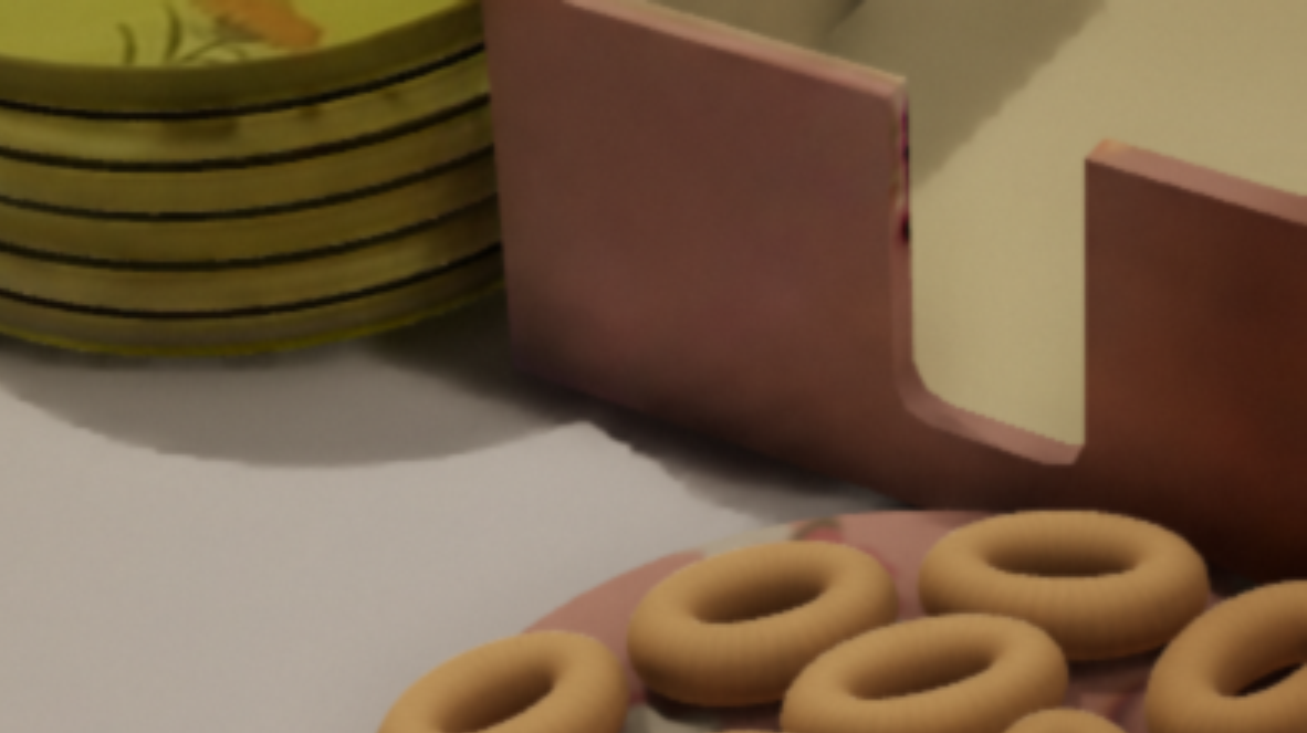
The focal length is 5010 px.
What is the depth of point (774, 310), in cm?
50.6
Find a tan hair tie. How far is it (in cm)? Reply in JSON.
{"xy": [754, 625], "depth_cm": 47.6}
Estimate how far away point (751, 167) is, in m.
0.497
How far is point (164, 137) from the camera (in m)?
0.520
